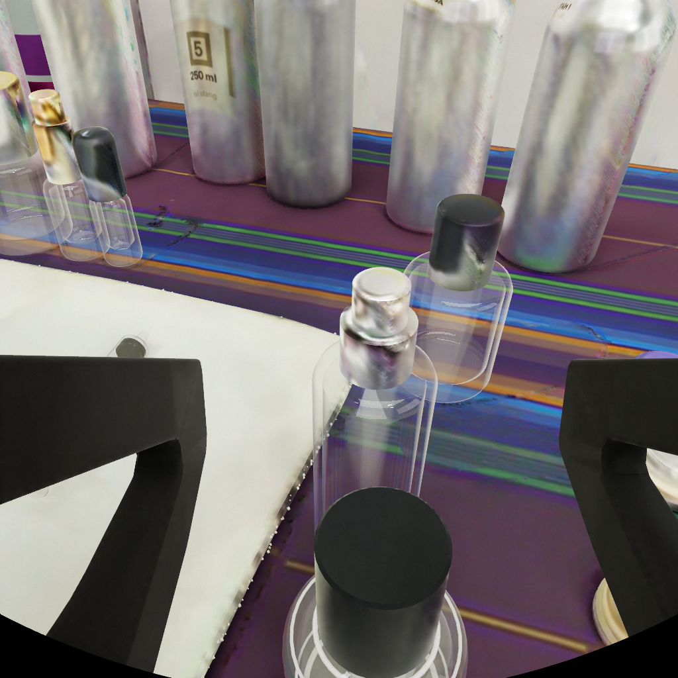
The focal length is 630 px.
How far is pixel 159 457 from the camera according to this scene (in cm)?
8.1

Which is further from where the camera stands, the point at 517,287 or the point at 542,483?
the point at 517,287

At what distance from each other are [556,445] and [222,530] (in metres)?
0.126

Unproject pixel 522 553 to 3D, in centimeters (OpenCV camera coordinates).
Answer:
(5.9, 6.9, 20.4)

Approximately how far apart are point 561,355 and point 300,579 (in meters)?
0.152

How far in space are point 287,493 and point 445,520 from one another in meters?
0.054

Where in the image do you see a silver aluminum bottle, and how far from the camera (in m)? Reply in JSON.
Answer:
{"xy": [307, 38], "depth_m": 0.317}

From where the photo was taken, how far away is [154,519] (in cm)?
7.5

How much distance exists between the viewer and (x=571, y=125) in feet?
0.918

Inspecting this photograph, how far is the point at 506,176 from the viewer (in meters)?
0.413

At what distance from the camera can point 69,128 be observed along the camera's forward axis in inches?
11.70

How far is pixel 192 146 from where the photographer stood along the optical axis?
15.71 inches

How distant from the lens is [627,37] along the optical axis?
10.02 inches

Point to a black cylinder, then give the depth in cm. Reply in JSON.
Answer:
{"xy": [379, 634], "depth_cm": 12.3}

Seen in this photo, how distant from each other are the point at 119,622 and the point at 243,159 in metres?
0.358

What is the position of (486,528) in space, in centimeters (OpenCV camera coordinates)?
(4.9, 6.3, 21.1)

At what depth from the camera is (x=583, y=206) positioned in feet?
0.989

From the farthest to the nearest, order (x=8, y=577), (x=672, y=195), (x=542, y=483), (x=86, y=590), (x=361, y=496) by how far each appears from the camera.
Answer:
(x=672, y=195) → (x=542, y=483) → (x=8, y=577) → (x=361, y=496) → (x=86, y=590)

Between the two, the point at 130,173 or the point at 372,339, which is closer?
the point at 372,339
